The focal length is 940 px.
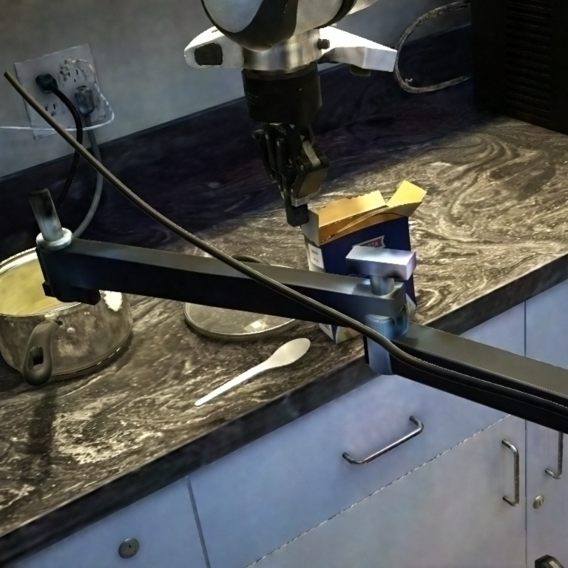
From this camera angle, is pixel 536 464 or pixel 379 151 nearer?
pixel 536 464

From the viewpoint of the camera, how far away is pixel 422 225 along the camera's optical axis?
129.6cm

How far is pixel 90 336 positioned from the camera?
1.058 m

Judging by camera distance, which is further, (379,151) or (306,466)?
(379,151)

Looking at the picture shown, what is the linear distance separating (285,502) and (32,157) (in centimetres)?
65.8

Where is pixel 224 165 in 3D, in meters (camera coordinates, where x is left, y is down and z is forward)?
(0.099, -0.197, 1.558)

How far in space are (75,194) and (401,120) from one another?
0.588 meters

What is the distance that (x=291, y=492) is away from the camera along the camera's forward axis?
1.076 m

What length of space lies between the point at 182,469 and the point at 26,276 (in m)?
0.356

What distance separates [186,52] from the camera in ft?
3.000

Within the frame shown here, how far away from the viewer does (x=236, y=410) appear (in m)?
0.988

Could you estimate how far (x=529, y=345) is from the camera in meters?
1.221

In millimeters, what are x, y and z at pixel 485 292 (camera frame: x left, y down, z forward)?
(-241, 10, 1126)

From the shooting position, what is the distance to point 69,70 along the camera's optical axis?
1371 millimetres

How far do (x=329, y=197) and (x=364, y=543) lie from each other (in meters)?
0.513

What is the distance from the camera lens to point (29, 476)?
93.9 centimetres

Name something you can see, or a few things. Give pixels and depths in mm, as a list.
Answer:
- grey plug [89,103]: 1376 mm
- grey cord [99,177]: 1416 mm
- white spoon [282,356]: 1057 mm
- black cable [78,122]: 1296 mm

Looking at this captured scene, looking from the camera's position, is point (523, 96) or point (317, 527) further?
point (523, 96)
